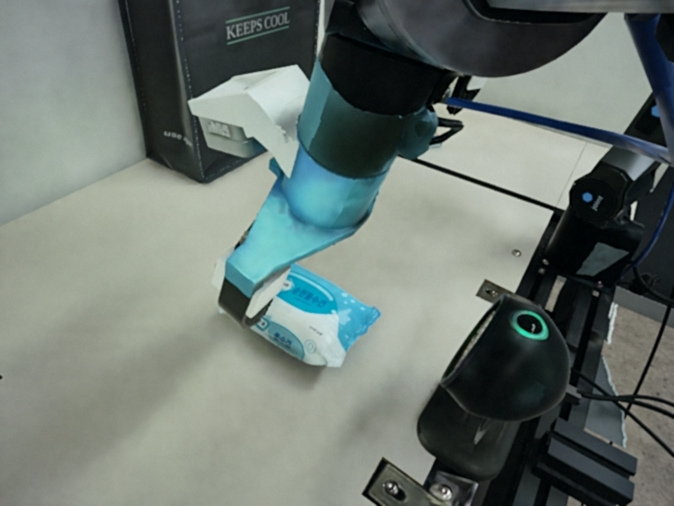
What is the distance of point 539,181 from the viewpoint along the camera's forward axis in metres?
0.776

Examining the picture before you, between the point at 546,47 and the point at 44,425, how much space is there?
1.512ft

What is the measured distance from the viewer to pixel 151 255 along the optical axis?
56.0cm

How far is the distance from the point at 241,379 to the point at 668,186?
154.2cm

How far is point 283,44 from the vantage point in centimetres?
70.6

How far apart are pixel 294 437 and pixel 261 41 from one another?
0.554 metres

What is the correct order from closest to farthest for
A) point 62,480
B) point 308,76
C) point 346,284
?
point 62,480 < point 346,284 < point 308,76

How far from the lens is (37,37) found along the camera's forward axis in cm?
52.8

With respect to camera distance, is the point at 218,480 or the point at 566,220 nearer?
the point at 218,480

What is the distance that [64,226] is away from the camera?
58.9 centimetres

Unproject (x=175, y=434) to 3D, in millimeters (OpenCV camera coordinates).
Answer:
(-141, 159, 389)

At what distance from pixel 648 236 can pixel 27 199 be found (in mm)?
1748

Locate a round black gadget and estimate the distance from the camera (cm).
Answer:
(496, 377), 30.5 cm

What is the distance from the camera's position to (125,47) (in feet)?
2.048

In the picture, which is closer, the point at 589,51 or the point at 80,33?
the point at 80,33

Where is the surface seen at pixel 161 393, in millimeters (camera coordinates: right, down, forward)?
(-166, 132, 418)

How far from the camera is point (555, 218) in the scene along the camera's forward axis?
0.702 meters

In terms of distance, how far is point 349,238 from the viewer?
0.615 metres
